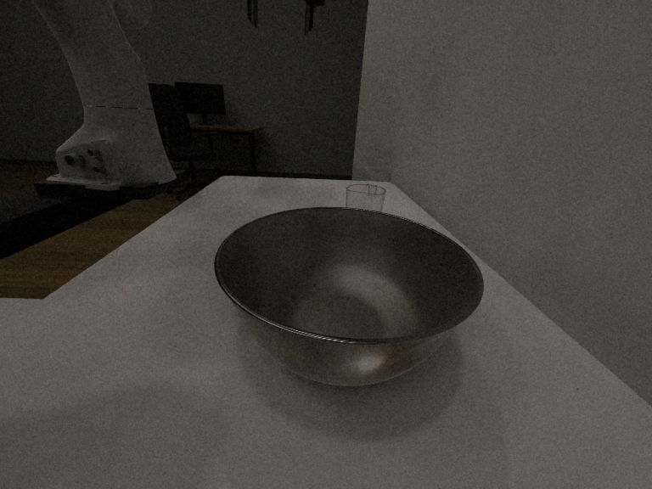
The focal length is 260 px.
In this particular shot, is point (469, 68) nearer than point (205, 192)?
Yes

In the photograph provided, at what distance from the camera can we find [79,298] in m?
0.28

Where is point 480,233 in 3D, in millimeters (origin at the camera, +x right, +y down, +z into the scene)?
(258, -18, 427)

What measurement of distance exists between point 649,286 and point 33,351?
20.87 inches

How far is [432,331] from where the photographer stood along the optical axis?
0.14 m

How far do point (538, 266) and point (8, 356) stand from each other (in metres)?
0.55

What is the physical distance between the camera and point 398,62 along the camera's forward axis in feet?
2.74

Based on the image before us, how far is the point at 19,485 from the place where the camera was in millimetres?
145

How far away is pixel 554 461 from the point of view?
168mm

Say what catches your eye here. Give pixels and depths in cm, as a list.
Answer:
- silver metal container (357, 278): 32.6 cm

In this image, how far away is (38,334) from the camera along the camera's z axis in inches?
9.37

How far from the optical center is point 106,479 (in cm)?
14.9

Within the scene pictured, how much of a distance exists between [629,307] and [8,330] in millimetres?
571

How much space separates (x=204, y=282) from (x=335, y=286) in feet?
0.54

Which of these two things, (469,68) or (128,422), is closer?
(128,422)

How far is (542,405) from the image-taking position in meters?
0.20

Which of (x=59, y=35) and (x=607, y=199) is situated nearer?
(x=607, y=199)

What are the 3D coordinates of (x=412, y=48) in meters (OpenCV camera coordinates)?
(0.244, -0.555, 0.726)
